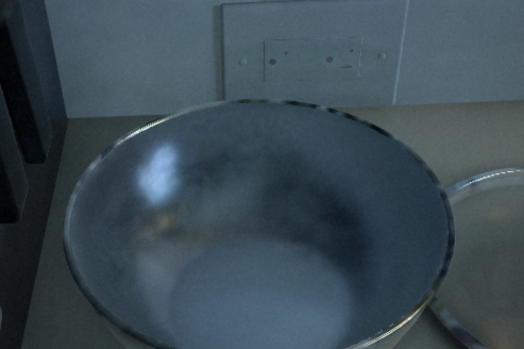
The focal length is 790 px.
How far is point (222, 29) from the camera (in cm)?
53.3
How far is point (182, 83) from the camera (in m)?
0.565
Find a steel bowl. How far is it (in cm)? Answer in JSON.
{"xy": [200, 247], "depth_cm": 47.9}
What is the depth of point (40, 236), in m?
0.487
